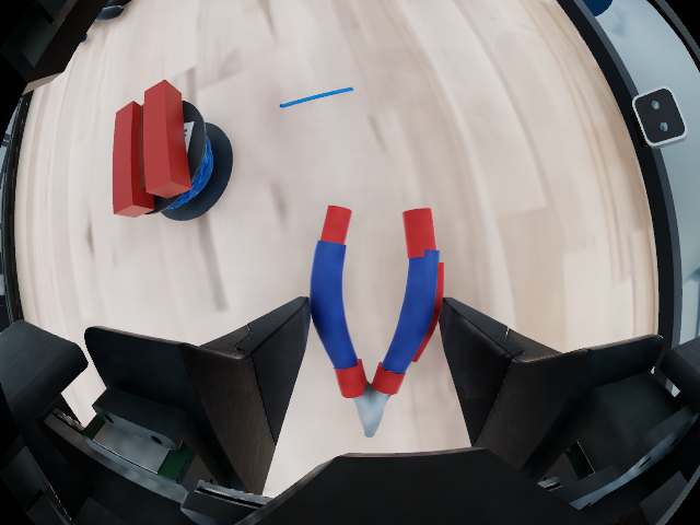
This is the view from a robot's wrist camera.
the spot at pixel x=568, y=273 vs the spot at pixel x=158, y=103 farther ... The spot at pixel x=568, y=273.
3D dist the spot at pixel x=62, y=147 to the spot at pixel x=93, y=113 ... 6 cm.
the spot at pixel x=62, y=147 depth ... 17 cm.
the spot at pixel x=154, y=211/the spot at pixel x=206, y=111 closer to camera ... The spot at pixel x=154, y=211.
straight-line distance the spot at pixel x=568, y=273 to the spot at pixel x=158, y=103 ... 27 cm.
the spot at pixel x=93, y=113 observed depth ... 17 cm.
the spot at pixel x=619, y=283 camera distance ... 15 cm.
